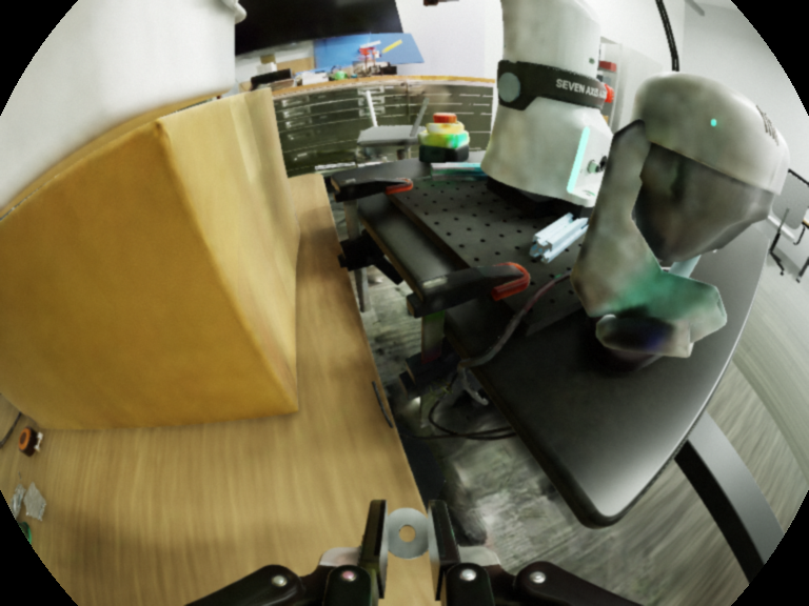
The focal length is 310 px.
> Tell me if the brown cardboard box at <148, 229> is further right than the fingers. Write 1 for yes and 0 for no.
0
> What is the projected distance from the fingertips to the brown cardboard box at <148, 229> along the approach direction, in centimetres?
1.8 cm in the pointing direction.
